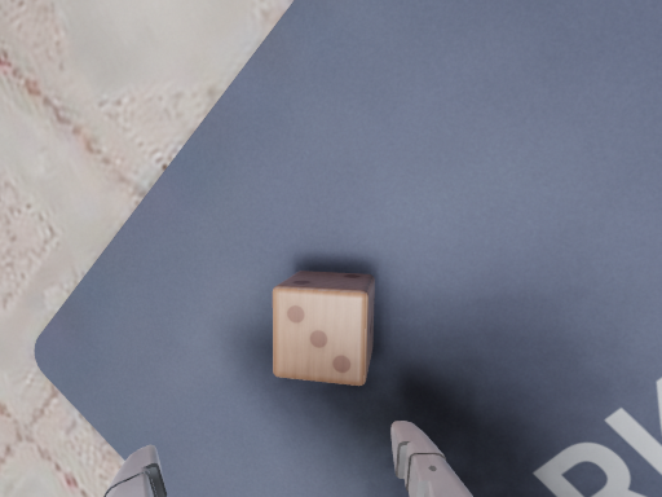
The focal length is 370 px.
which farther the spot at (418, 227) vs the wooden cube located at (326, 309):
spot at (418, 227)
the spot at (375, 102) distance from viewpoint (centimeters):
12.7
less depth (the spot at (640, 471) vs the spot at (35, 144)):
spot at (640, 471)
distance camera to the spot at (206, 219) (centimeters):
14.4
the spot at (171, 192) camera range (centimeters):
14.5
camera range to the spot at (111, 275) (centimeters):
15.5
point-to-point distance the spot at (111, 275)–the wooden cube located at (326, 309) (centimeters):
10.3
